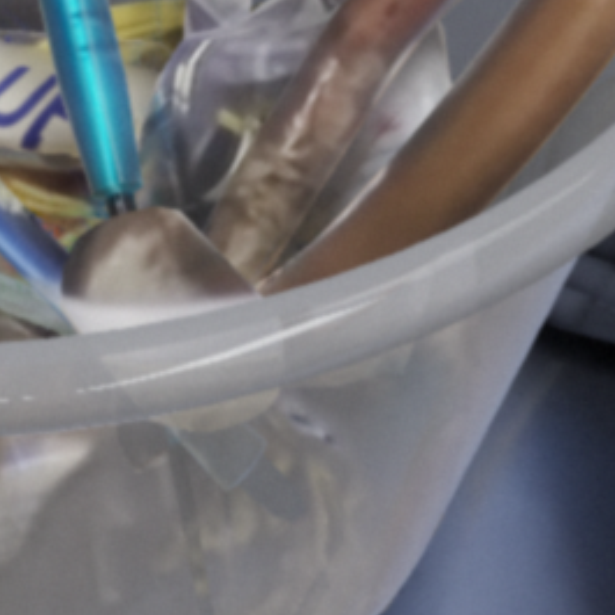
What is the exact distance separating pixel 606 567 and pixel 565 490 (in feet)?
0.042

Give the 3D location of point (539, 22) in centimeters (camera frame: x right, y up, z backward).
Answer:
(2.1, 2.6, -11.8)

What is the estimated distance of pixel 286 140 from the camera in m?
0.156

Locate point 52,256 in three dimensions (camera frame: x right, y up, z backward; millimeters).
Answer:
(-26, 5, -129)

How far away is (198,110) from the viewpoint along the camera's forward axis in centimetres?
16.1

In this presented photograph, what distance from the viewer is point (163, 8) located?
21.1cm

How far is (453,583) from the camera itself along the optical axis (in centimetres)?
17.7

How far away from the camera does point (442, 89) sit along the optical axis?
18.4cm

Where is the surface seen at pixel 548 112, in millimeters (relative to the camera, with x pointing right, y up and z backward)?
(21, 17, -119)

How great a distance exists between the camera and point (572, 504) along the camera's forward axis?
0.616 feet

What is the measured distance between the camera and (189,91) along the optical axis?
15.8 cm

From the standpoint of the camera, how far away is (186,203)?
0.164 metres

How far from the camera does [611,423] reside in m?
0.198
